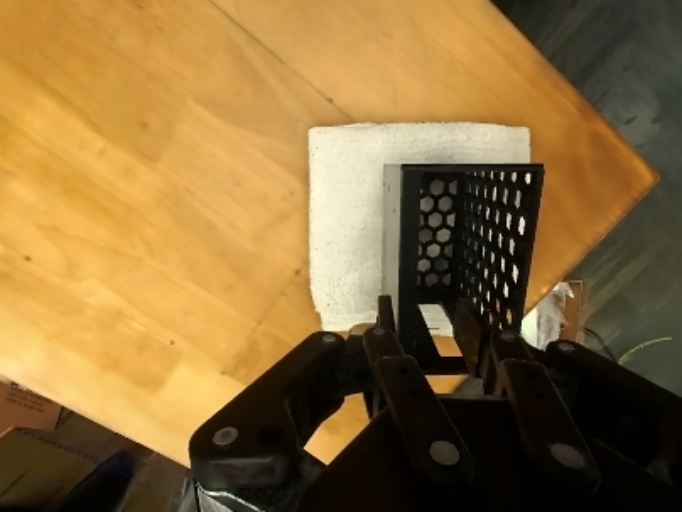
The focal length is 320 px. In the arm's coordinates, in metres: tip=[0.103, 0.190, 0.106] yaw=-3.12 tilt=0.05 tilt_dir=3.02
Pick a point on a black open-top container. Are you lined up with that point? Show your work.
Black open-top container: at (405, 271)
Spot straight below the gripper: (413, 292)
Offset right in the image ≈ -0.006 m
Offset up in the image ≈ 0.013 m
Image right, in the arm's axes = (cos(yaw), sin(yaw)) = (cos(-3.12), sin(-3.12)) = (-1.000, -0.022)
Image up, in the arm's axes = (-sin(yaw), cos(yaw)) = (0.022, -1.000)
Move = offset right * image right + offset up * image up = -0.006 * (-1.000, -0.022) + 0.013 * (0.022, -1.000) = (0.006, -0.013) m
Target = tip + move = (0.103, 0.190) + (0.006, -0.013) = (0.109, 0.177) m
Length of the move = sqrt(0.006^2 + (-0.013)^2) = 0.014 m
Lined up (within 0.02 m)? 0.014 < 0.02, so yes
